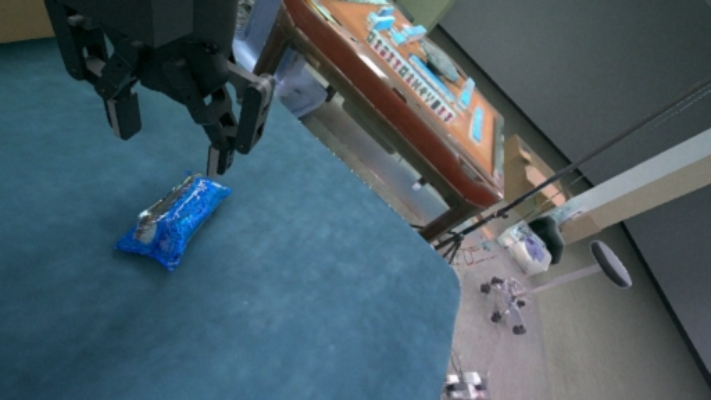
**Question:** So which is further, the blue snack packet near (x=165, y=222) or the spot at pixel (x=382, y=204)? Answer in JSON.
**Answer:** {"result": "spot at pixel (x=382, y=204)"}

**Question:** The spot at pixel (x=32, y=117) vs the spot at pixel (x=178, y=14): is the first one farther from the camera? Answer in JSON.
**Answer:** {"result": true}

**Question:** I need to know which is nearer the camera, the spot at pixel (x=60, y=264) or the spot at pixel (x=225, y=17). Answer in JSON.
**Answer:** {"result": "spot at pixel (x=225, y=17)"}

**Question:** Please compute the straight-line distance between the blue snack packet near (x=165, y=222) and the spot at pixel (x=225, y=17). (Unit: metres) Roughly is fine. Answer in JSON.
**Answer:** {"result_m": 0.21}

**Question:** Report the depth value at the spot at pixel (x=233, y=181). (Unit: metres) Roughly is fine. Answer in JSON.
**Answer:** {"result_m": 0.40}

